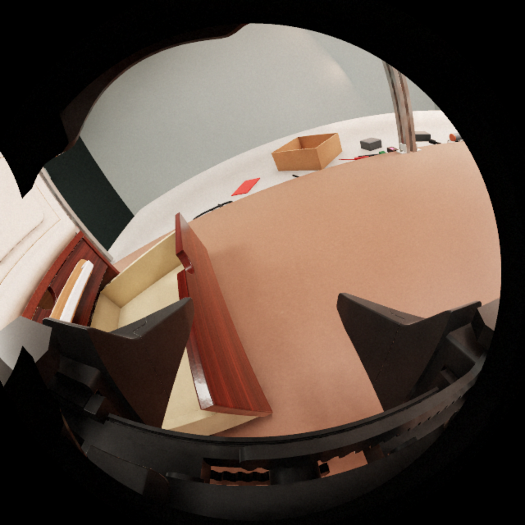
Am I, at my fingertips, closer than 22 inches to the point at (299, 220)?
[1] No
[2] Yes
Answer: [2] Yes
pointing at the point at (368, 173): required horizontal and vertical move
[1] 10.5 inches to the left, then 5.6 inches down
[2] 10.5 inches to the right, then 5.6 inches up
[3] 10.5 inches to the right, then 5.6 inches down
[4] 10.5 inches to the left, then 5.6 inches up
Answer: [2] 10.5 inches to the right, then 5.6 inches up
Compute the left/right, up/down and forward/back components of the move to the point at (45, 248), in the hand frame.
[1] 12.1 inches to the right, then 1.1 inches up, then 3.0 inches forward
[2] 12.1 inches to the left, then 1.1 inches down, then 3.0 inches forward
[3] 12.1 inches to the right, then 1.1 inches down, then 3.0 inches forward
[4] 12.1 inches to the left, then 1.1 inches up, then 3.0 inches forward
Answer: [4] 12.1 inches to the left, then 1.1 inches up, then 3.0 inches forward
Tell me the distance between the camera and the point at (368, 173).
[1] 22.7 inches
[2] 15.3 inches
[3] 10.4 inches
Answer: [2] 15.3 inches
